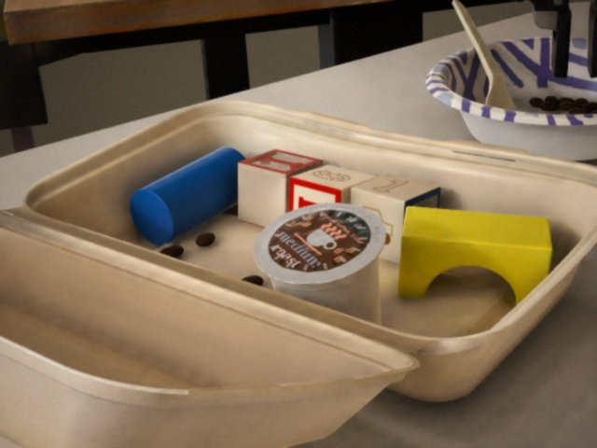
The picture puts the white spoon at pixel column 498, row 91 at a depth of 0.610 m.
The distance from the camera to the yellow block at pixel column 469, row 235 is 0.432 m.
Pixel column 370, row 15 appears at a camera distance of 0.903 m.
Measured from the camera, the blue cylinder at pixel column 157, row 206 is 0.499 m away.
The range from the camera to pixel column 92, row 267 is 0.405 m.
